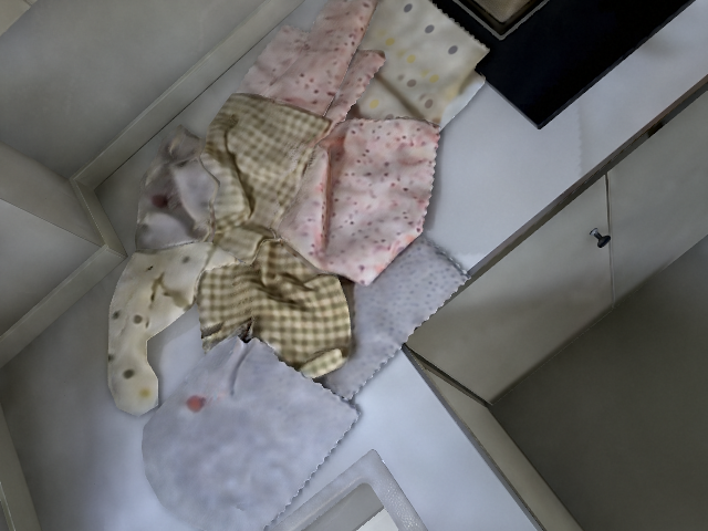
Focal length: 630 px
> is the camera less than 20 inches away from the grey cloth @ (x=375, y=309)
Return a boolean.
False
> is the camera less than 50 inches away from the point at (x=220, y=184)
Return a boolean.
True
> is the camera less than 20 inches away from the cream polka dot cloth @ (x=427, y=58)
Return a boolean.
False
